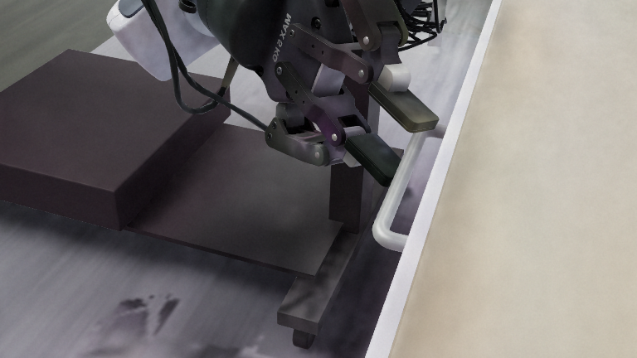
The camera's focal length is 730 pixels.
The estimated depth of the spot at pixel <474, 229> from the camera is 0.15 meters.
The distance between the lens and the spot at pixel <203, 77> is 1.61 meters.
The distance between the lens and the spot at pixel <304, 133> is 0.47 meters.
Checking the spot at pixel <238, 150> against the spot at pixel <517, 21>, the one with less depth is the spot at pixel <517, 21>.
